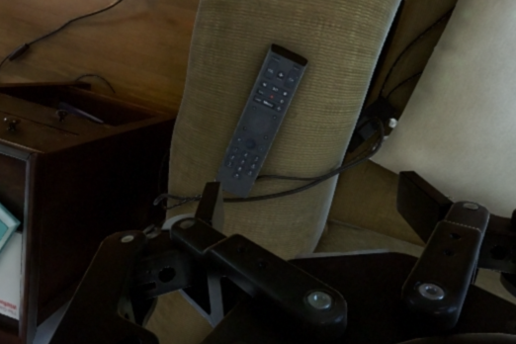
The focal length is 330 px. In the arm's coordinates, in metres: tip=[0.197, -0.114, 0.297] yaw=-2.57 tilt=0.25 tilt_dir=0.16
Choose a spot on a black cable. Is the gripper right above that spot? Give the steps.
Black cable: pixel (246, 199)
Where the gripper would land: (322, 119)
Offset right in the image: about -0.096 m
Offset up in the image: about -0.098 m
Image right, in the arm's axes = (cos(yaw), sin(yaw)) = (cos(-2.57), sin(-2.57)) = (-0.841, -0.541)
Image up, in the arm's axes = (-sin(yaw), cos(yaw)) = (0.541, -0.841)
Move = offset right * image right + offset up * image up = -0.096 * (-0.841, -0.541) + (-0.098) * (0.541, -0.841) = (0.028, 0.134) m
Target = tip + move = (0.197, -0.114) + (0.028, 0.134) = (0.225, 0.020) m
Length of the move = sqrt(0.028^2 + 0.134^2) = 0.137 m
Lined up (within 0.02 m)? 0.137 >= 0.02, so no
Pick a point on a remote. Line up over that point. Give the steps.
Remote: pixel (287, 63)
Where the gripper would land: (322, 119)
Offset right in the image: about -0.037 m
Offset up in the image: about 0.069 m
Image right, in the arm's axes = (cos(yaw), sin(yaw)) = (cos(-2.57), sin(-2.57)) = (-0.841, -0.541)
Image up, in the arm's axes = (-sin(yaw), cos(yaw)) = (0.541, -0.841)
Move = offset right * image right + offset up * image up = -0.037 * (-0.841, -0.541) + 0.069 * (0.541, -0.841) = (0.068, -0.038) m
Target = tip + move = (0.197, -0.114) + (0.068, -0.038) = (0.265, -0.152) m
Length of the move = sqrt(0.068^2 + (-0.038)^2) = 0.078 m
Lined up to begin with (within 0.02 m)? 0.078 >= 0.02, so no
